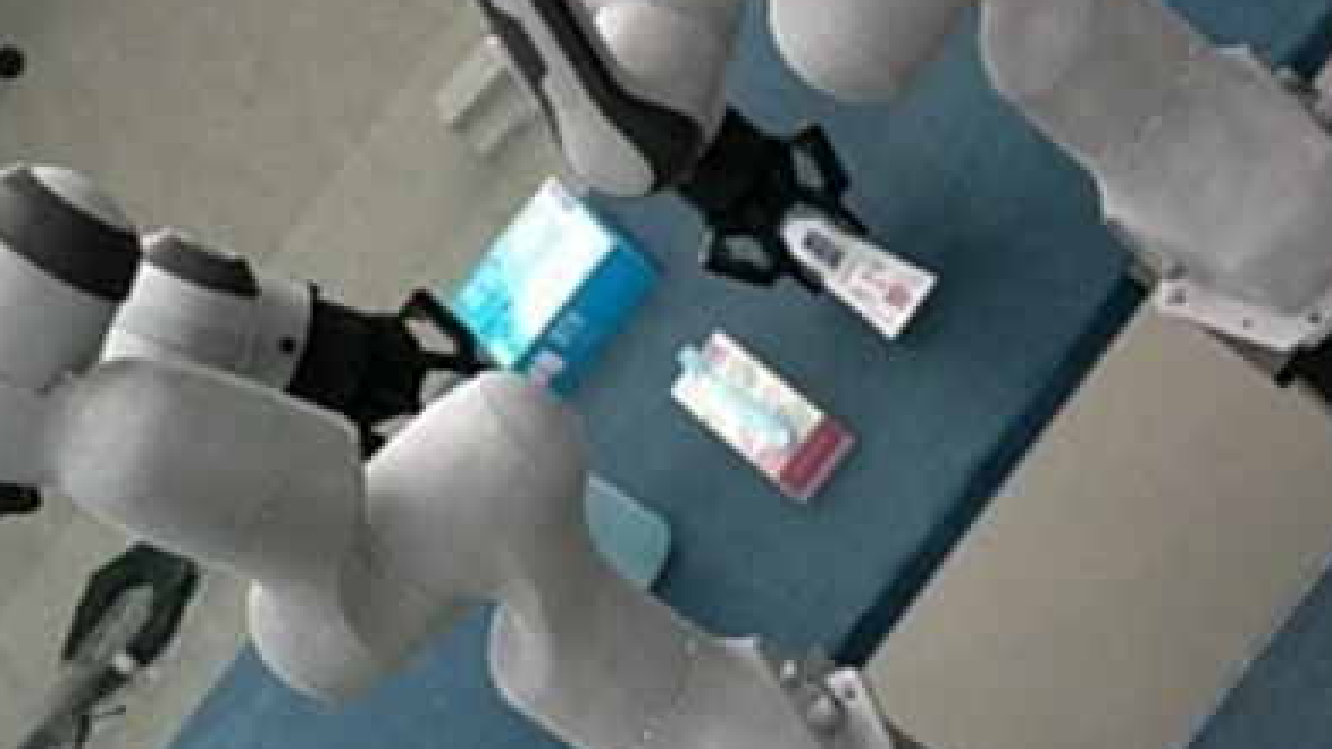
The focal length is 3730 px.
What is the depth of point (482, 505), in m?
2.276
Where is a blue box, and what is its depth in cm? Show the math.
Pixel: (587, 280)
Edge pixels: (494, 359), (609, 221)
Span in pixels = sqrt((609 - 494)**2 + (359 - 221)**2) = 180 px
True span ~ 15.0 cm
Distance = focal length * true span / span in pixels = 3730 * 15.0 / 180 = 310.8 cm
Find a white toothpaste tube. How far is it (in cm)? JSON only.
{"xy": [901, 284], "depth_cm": 268.3}
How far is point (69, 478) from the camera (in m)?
2.120
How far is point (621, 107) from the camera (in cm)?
246.0
